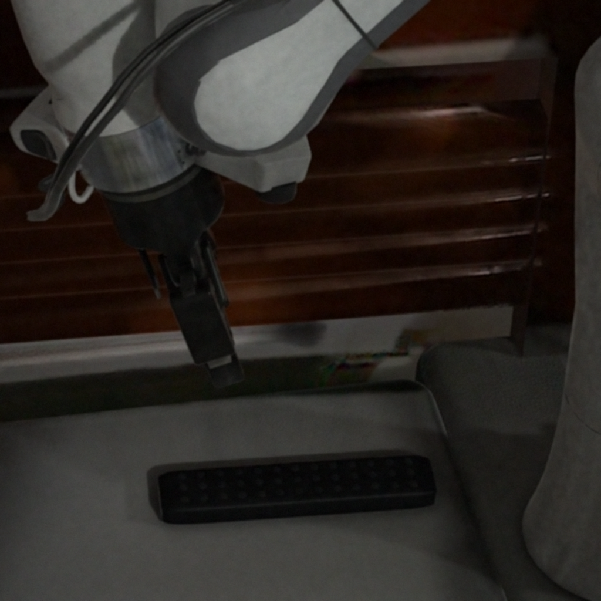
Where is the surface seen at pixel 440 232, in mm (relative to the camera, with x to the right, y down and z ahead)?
(106, -52, 1740)

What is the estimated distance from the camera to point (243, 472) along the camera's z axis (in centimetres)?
168.2

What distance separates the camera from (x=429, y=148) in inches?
66.33

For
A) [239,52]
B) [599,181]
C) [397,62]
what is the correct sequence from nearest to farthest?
[239,52] < [599,181] < [397,62]

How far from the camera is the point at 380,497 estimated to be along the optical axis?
1670 millimetres

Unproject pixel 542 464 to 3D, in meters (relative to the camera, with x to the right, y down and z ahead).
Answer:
(0.183, 0.124, 1.731)

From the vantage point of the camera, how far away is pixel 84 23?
1337 mm

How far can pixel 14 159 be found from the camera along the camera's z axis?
1.64 m

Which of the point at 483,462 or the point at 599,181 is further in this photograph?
the point at 483,462

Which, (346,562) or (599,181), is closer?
(599,181)

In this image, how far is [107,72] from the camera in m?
1.36

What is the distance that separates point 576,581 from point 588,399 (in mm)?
155

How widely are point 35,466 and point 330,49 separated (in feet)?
1.81

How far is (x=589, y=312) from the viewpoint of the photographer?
4.979 ft

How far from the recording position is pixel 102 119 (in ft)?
4.10

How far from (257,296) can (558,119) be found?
10.57 inches

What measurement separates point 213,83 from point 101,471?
51.2cm
